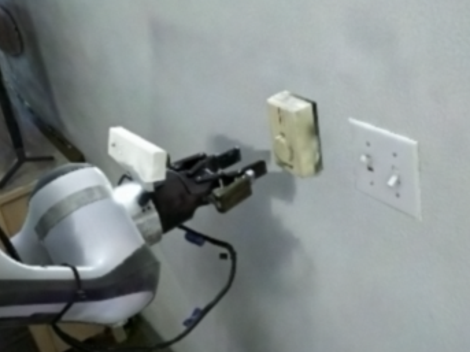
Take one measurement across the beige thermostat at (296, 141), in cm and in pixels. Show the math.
Physical size ≈ 12.9 cm
Edges: (289, 91), (301, 177)
Size in pixels = √((301 - 289)² + (177 - 91)²) = 87 px
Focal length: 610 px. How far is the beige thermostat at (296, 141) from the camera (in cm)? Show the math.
Distance from the camera = focal length × physical size / size in pixels = 610 × 12.9 / 87 = 90.4 cm
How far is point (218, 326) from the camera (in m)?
1.579
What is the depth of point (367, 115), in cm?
79.4
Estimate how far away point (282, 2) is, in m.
0.867
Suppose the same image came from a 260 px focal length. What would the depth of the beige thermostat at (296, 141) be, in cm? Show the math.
Distance from the camera = focal length × physical size / size in pixels = 260 × 12.9 / 87 = 38.6 cm
